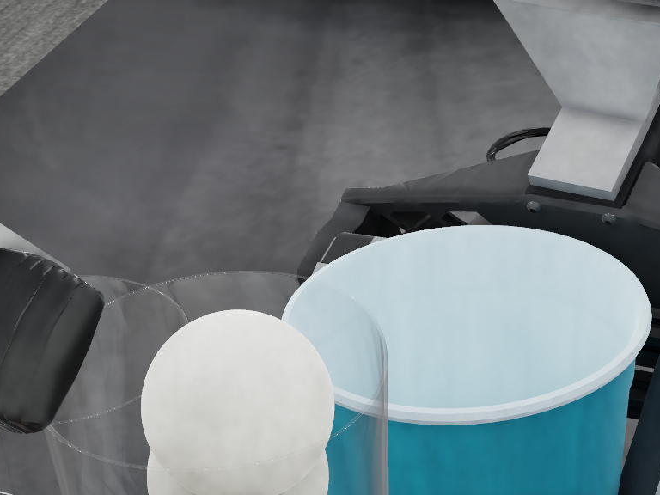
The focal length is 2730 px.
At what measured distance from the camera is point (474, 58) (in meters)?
1.083

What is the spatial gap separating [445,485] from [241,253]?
32.7cm

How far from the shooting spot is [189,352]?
21.35 inches

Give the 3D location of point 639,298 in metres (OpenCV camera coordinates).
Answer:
(0.076, 0.013, 0.675)

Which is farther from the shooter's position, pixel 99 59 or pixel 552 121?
pixel 99 59

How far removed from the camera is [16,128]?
1066mm

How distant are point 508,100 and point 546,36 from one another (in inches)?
12.33

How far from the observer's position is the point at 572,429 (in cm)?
65.3

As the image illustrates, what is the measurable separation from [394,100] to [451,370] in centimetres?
34.3

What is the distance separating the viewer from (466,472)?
0.652m

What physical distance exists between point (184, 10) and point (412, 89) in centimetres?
12.6

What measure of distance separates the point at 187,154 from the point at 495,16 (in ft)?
0.506

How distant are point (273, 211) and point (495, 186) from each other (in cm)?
25.2

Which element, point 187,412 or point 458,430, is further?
point 458,430

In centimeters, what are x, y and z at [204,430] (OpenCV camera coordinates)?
(-2.5, 3.6, 53.7)

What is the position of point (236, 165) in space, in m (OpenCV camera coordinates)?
(-0.035, -0.031, 1.026)

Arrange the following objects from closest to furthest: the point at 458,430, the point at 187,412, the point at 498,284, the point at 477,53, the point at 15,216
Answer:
the point at 187,412, the point at 458,430, the point at 498,284, the point at 15,216, the point at 477,53

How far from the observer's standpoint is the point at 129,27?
113.3cm

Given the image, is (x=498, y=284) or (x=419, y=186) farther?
(x=419, y=186)

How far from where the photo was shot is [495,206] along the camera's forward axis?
75.0 centimetres

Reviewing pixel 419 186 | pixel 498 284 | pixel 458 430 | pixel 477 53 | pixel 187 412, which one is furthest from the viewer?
pixel 477 53

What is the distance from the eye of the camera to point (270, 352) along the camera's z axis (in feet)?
1.775

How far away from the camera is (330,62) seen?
42.92 inches
